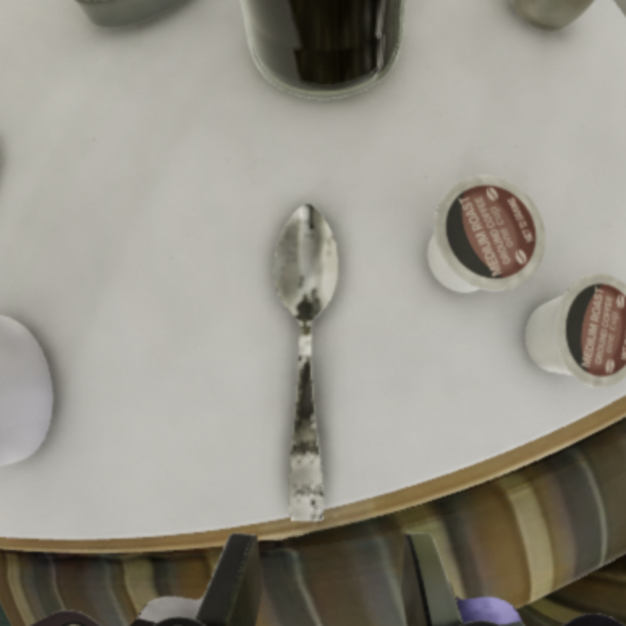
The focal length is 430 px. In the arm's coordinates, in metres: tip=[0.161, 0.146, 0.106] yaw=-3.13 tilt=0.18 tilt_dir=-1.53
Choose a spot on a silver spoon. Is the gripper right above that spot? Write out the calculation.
Silver spoon: at (311, 245)
Going straight down, the gripper lands at: (336, 473)
Offset right in the image ~ -0.012 m
Offset up in the image ~ 0.112 m
Image right, in the arm's axes = (cos(yaw), sin(yaw)) = (cos(-3.13), sin(-3.13)) = (-1.000, -0.012)
Image up, in the arm's axes = (-sin(yaw), cos(yaw)) = (0.012, -1.000)
Move = offset right * image right + offset up * image up = -0.012 * (-1.000, -0.012) + 0.112 * (0.012, -1.000) = (0.013, -0.112) m
New position = tip + move = (0.161, 0.146) + (0.013, -0.112) = (0.174, 0.034) m
Length of the move = sqrt(0.013**2 + (-0.112)**2) = 0.113 m
Lined up (within 0.02 m)? 0.113 >= 0.02, so no
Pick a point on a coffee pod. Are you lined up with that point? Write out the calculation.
Coffee pod: at (507, 228)
Going straight down, the gripper lands at: (336, 473)
Offset right in the image ~ 0.071 m
Offset up in the image ~ 0.107 m
Image right, in the arm's axes = (cos(yaw), sin(yaw)) = (cos(-3.13), sin(-3.13)) = (-1.000, -0.012)
Image up, in the arm's axes = (-sin(yaw), cos(yaw)) = (0.012, -1.000)
Move = offset right * image right + offset up * image up = 0.071 * (-1.000, -0.012) + 0.107 * (0.012, -1.000) = (-0.070, -0.108) m
New position = tip + move = (0.161, 0.146) + (-0.070, -0.108) = (0.091, 0.038) m
Length of the move = sqrt((-0.070)**2 + (-0.108)**2) = 0.129 m
Lined up (within 0.02 m)? 0.129 >= 0.02, so no
